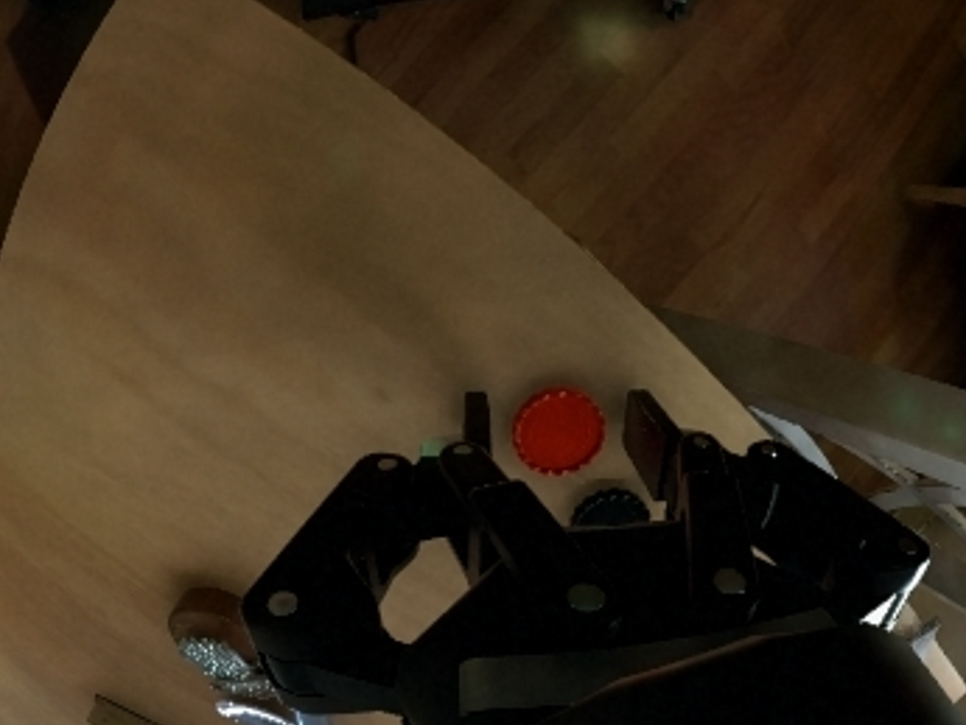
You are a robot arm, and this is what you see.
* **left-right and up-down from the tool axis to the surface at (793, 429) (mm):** 274 right and 127 down
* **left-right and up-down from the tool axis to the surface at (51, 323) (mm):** 201 left and 38 up
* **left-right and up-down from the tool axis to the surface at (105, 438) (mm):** 185 left and 13 down
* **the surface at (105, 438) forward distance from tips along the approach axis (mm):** 5
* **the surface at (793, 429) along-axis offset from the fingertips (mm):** 206
